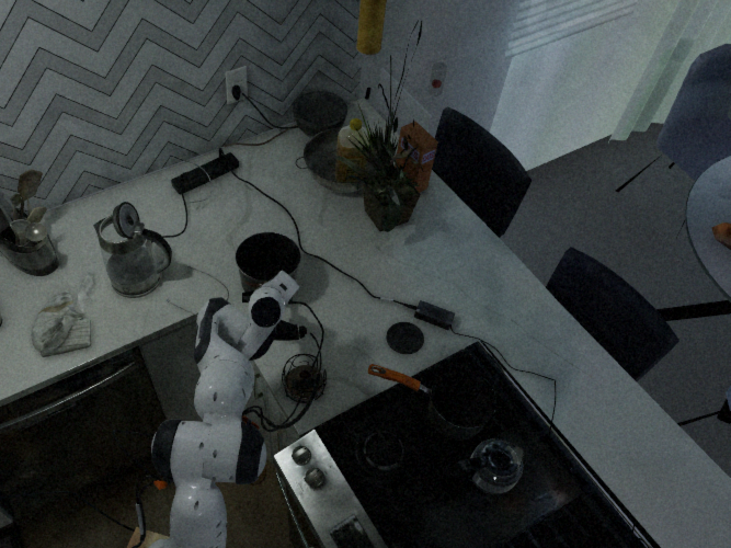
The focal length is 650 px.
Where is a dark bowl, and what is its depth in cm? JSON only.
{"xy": [311, 106], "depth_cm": 242.9}
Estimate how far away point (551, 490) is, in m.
1.664
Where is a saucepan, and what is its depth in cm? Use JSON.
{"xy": [452, 391], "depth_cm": 180.9}
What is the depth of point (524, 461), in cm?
170.7
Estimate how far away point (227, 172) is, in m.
2.329
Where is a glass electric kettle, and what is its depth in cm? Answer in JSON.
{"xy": [125, 271], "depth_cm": 191.3}
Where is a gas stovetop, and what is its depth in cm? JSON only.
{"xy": [328, 424], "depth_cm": 177.1}
